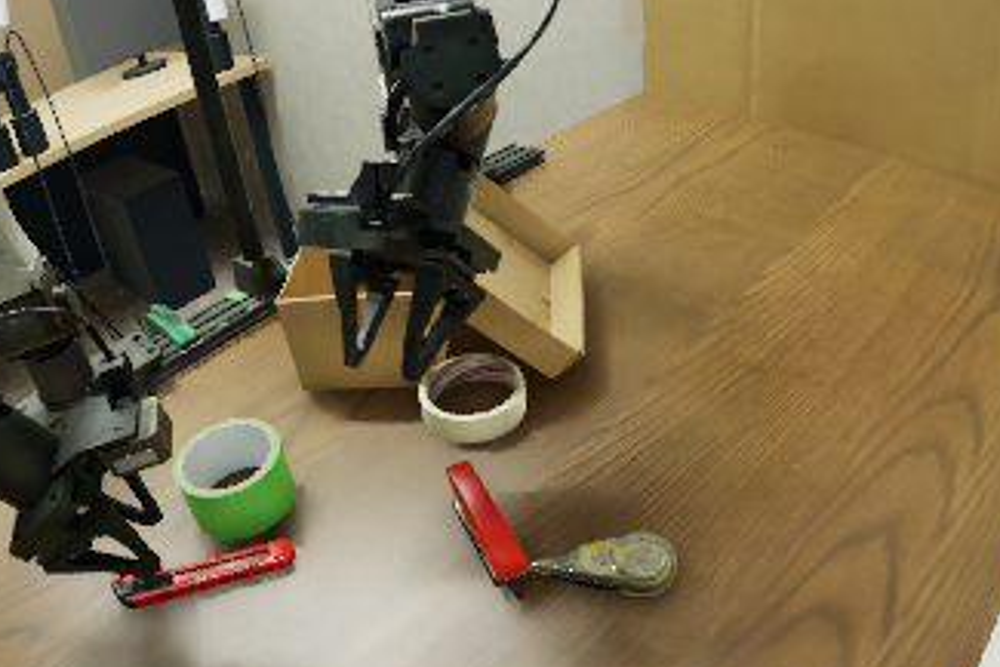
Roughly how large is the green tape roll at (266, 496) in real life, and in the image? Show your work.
Physical span ≈ 8.5 cm
Opposite edges: (188, 503), (285, 454)
Span in the image = √((285 - 188)² + (503 - 454)²) = 109 px
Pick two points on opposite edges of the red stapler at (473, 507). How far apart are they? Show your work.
Physical span ≈ 10.3 cm
Opposite edges: (449, 464), (519, 587)
Span in the image = √((519 - 449)² + (587 - 464)²) = 142 px
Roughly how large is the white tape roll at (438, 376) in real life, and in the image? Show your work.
Physical span ≈ 9.1 cm
Opposite edges: (418, 398), (526, 398)
Span in the image = 526 - 418 = 108 px
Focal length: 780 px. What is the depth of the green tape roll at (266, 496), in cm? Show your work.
Distance = focal length · physical span / span in the image = 780 · 8.5 / 109 = 60.8 cm
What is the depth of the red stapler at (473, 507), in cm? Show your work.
Distance = focal length · physical span / span in the image = 780 · 10.3 / 142 = 56.6 cm
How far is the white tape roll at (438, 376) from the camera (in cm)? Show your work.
Distance = focal length · physical span / span in the image = 780 · 9.1 / 108 = 65.7 cm
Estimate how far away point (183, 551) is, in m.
0.59
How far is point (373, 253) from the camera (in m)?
0.51
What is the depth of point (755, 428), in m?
0.61
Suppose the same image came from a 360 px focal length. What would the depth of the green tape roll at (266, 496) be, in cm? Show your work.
Distance = focal length · physical span / span in the image = 360 · 8.5 / 109 = 28.1 cm
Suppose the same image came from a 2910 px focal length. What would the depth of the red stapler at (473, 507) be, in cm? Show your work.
Distance = focal length · physical span / span in the image = 2910 · 10.3 / 142 = 211.1 cm
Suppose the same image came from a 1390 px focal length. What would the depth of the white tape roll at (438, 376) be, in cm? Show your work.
Distance = focal length · physical span / span in the image = 1390 · 9.1 / 108 = 117.1 cm
